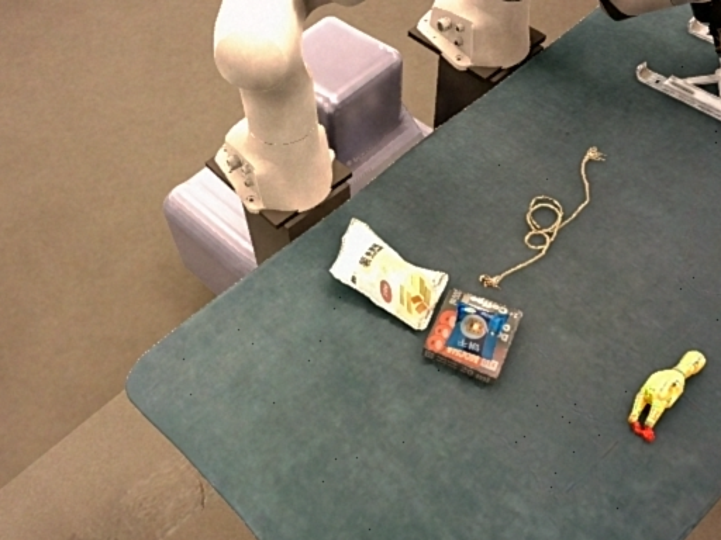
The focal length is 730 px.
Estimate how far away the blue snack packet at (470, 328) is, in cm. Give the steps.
Real size ≈ 6.4 cm
Opposite edges: (455, 323), (498, 337)
Size in the image = √((498 - 455)² + (337 - 323)²) = 45 px
Depth = focal length × real size / size in the image = 730 × 6.4 / 45 = 103.8 cm
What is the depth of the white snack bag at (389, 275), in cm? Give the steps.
Real size ≈ 17.1 cm
Opposite edges: (341, 246), (436, 304)
Size in the image = √((436 - 341)² + (304 - 246)²) = 111 px
Depth = focal length × real size / size in the image = 730 × 17.1 / 111 = 112.5 cm
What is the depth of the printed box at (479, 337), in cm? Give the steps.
Real size ≈ 11.0 cm
Opposite edges: (436, 319), (508, 349)
Size in the image = √((508 - 436)² + (349 - 319)²) = 78 px
Depth = focal length × real size / size in the image = 730 × 11.0 / 78 = 102.9 cm
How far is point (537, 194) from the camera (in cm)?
120.7
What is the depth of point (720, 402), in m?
0.99
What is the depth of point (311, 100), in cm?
108.4
